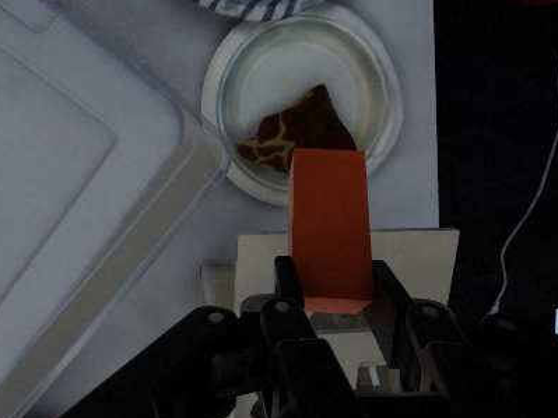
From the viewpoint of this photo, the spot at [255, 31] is 0.297 metres away.
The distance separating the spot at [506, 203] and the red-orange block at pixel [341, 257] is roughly 1.343 metres.
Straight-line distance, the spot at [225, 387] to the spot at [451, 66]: 1.217 metres.
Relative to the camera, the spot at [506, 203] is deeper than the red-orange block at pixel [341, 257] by 1.178 metres.
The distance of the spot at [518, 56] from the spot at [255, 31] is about 1.152 metres.
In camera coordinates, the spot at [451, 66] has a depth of 1.162 metres.
